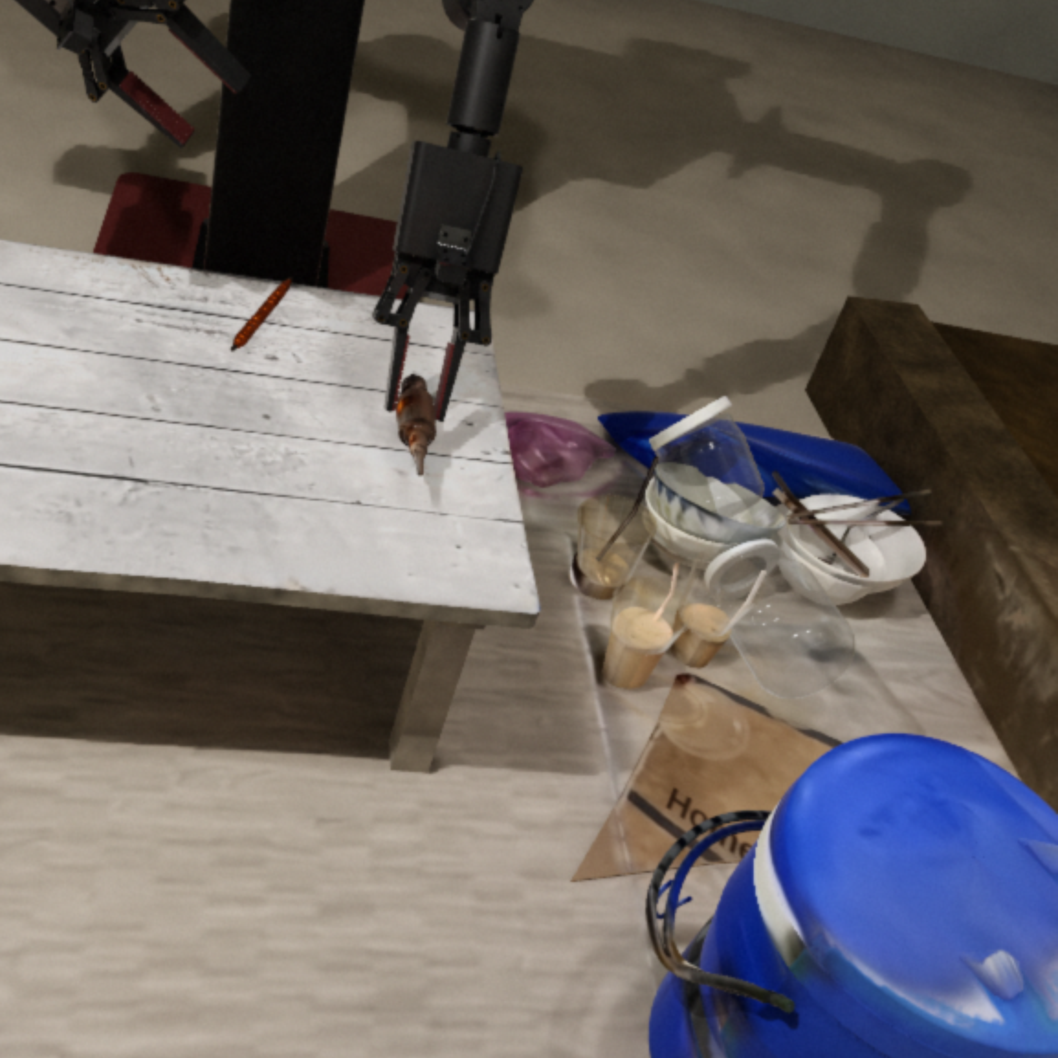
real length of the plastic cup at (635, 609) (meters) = 0.12
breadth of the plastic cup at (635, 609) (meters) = 0.07
